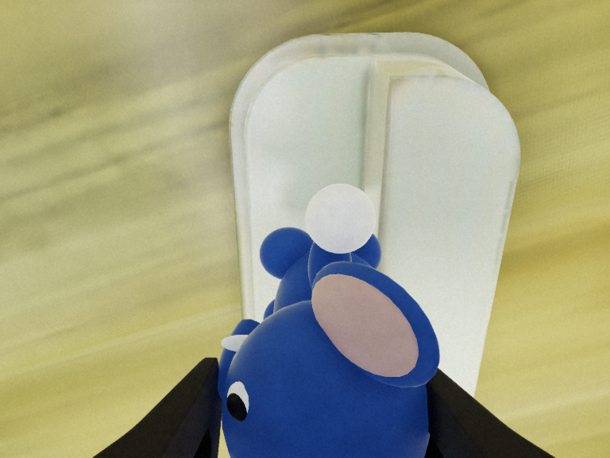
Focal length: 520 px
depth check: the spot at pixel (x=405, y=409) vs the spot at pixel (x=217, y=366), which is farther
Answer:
Farther: the spot at pixel (x=217, y=366)
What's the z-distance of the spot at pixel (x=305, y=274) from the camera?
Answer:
Roughly 124 mm.
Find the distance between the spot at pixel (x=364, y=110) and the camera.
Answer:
I'd say 176 mm.
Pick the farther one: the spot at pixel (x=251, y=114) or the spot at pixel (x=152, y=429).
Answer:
The spot at pixel (x=251, y=114) is the more distant one.
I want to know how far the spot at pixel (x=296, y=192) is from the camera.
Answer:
It's roughly 189 mm from the lens.
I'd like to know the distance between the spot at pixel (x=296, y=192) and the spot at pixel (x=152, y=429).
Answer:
It's about 121 mm.
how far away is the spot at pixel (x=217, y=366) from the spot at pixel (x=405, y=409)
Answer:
That's roughly 41 mm.
